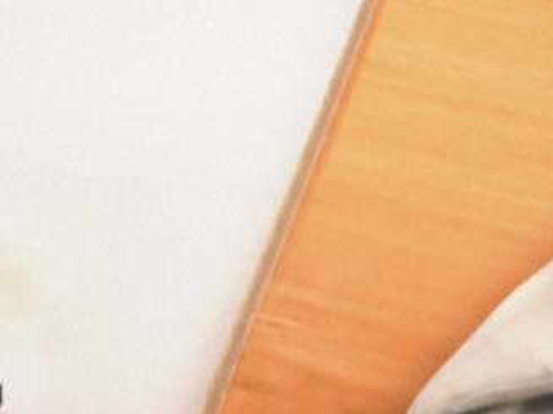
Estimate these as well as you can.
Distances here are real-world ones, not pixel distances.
(1) How far from point 38,16 is point 523,370?
Solution: 8.8 inches
(2) I want to know how far point 376,382 is from the camera.
Solution: 11.1 inches
(3) I'd like to know the distance between point 376,382 and point 252,195.
Solution: 3.4 inches
(4) the depth at point 24,27?
Solution: 15.3 inches
(5) How far is point 552,313 located from point 144,321?
Solution: 4.7 inches
(6) Is point 523,370 in front of point 252,195, as seen from the camera? Reply YES or NO.
Solution: YES
